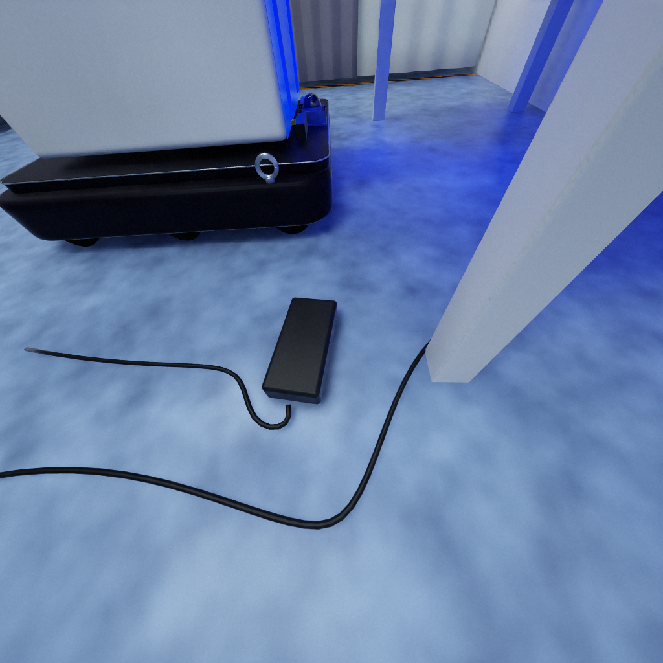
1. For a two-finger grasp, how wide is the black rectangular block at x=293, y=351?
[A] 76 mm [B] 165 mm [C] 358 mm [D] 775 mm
A
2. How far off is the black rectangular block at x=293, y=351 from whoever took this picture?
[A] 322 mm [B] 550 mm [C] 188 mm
A
